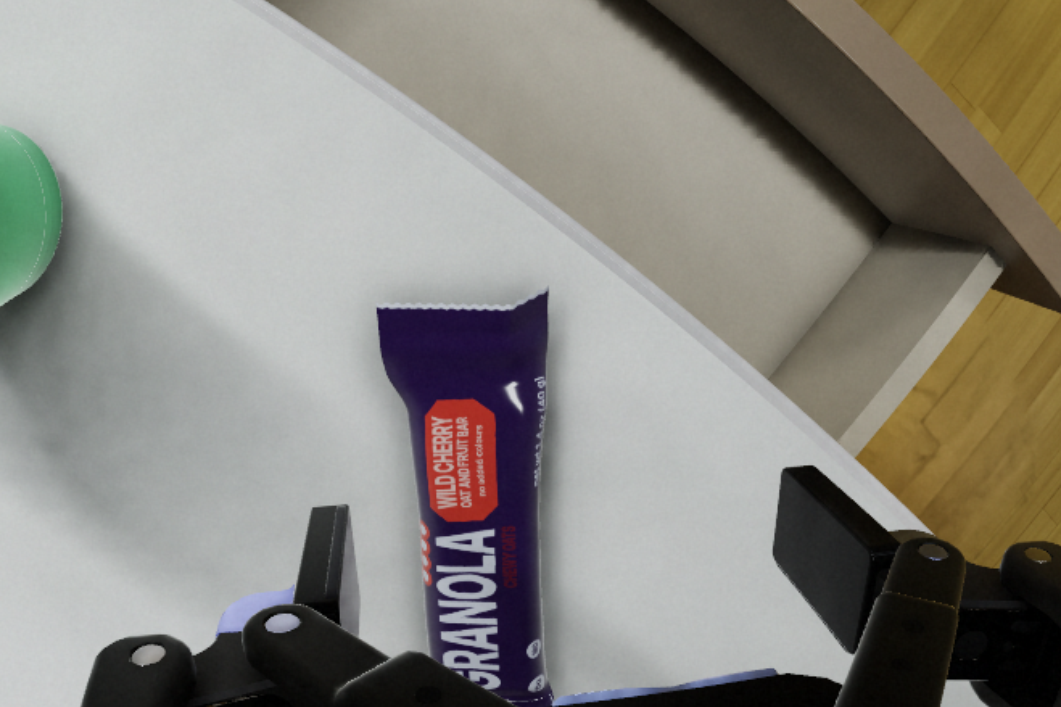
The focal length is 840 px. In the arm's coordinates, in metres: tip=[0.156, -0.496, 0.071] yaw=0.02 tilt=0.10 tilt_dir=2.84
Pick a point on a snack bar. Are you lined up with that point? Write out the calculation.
Snack bar: pixel (490, 607)
Where the gripper would land: (538, 408)
Error right in the picture ≈ -0.016 m
Error up in the picture ≈ -0.062 m
Picture right, in the arm's axes = (cos(yaw), sin(yaw)) = (cos(0.02), sin(0.02)) = (1.000, 0.020)
Picture up, in the arm's axes = (-sin(yaw), cos(yaw)) = (-0.020, 1.000)
Move = error right × picture right + error up × picture up = -0.016 × (1.000, 0.020) + (-0.062) × (-0.020, 1.000) = (-0.015, -0.062) m
New position = tip + move = (0.156, -0.496) + (-0.015, -0.062) = (0.141, -0.558) m
Length of the move = √((-0.015)² + (-0.062)²) = 0.064 m
Lined up (within 0.02 m)? 0.064 ≥ 0.02, so no
